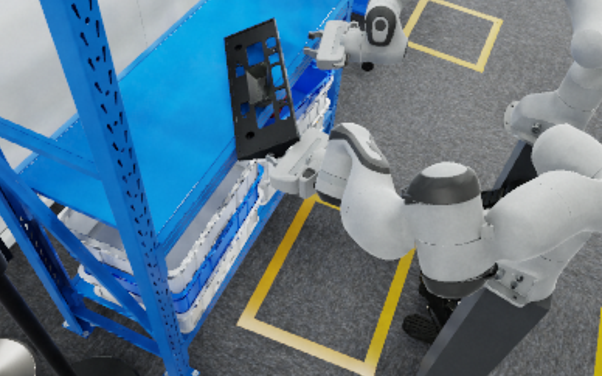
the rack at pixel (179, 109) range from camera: 146 centimetres
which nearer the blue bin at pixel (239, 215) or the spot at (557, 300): the blue bin at pixel (239, 215)
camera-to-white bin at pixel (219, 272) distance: 171 centimetres
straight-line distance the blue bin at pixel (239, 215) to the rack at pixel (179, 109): 39 centimetres
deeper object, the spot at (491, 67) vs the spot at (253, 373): the spot at (491, 67)
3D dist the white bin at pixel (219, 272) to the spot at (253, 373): 40 centimetres
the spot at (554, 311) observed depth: 206 centimetres
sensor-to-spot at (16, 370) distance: 177 centimetres
